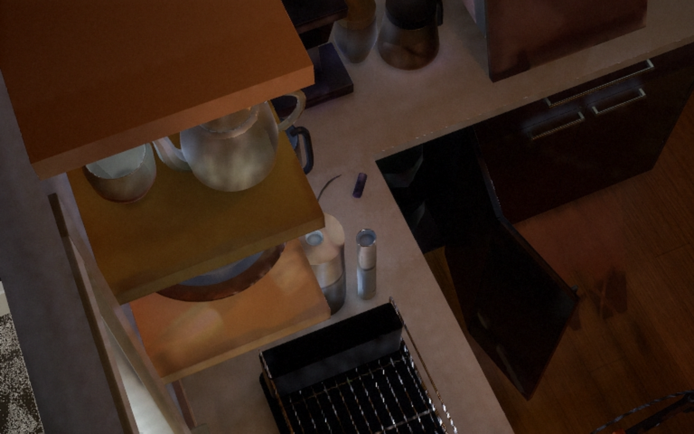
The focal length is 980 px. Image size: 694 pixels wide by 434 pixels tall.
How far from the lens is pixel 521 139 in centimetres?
276.7

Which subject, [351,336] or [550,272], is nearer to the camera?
[351,336]

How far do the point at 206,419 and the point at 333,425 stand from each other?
0.282 meters

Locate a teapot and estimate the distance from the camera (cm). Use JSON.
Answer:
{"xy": [234, 156], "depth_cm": 128.8}

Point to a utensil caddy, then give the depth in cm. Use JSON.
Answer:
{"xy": [370, 334], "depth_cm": 217.4}

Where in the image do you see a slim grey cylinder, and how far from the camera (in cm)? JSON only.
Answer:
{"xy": [365, 281], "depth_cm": 217.8}

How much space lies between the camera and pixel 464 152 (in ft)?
8.617

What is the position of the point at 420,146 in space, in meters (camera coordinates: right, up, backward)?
(0.218, 0.210, -2.902)

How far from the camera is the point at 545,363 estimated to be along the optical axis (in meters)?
2.690

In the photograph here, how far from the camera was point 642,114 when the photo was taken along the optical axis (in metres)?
2.956

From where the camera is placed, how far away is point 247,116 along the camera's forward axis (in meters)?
1.273

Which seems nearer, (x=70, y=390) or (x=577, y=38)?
(x=70, y=390)

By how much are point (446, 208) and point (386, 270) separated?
0.807m

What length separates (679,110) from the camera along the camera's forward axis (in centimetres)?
304.2

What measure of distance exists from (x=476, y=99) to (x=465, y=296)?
0.730 m

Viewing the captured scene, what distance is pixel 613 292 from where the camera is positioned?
326.3 centimetres

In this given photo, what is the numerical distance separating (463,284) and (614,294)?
588mm

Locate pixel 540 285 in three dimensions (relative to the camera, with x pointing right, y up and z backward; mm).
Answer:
(478, -168, -2418)

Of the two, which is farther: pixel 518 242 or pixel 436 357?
pixel 518 242

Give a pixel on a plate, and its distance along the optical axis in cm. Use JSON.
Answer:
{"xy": [184, 294], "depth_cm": 161.3}

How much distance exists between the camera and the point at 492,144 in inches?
106.90
